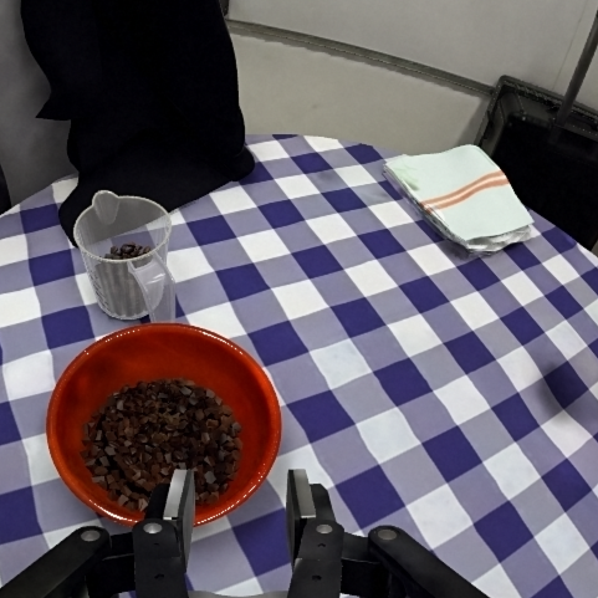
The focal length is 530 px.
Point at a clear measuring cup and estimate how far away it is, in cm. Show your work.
Location: (123, 295)
Edges: (124, 196), (124, 319)
Apparent size = 319 - 196 = 123 px
Real size ~ 11.0 cm
Distance = focal length * real size / apparent size = 530 * 11.0 / 123 = 47.4 cm
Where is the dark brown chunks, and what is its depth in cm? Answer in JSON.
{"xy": [134, 484], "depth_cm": 35.3}
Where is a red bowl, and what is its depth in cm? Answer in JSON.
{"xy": [210, 352], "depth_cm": 40.6}
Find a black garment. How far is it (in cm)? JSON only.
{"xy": [133, 52], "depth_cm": 57.3}
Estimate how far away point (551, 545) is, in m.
0.351
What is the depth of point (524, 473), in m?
0.397
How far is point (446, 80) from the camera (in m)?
1.398
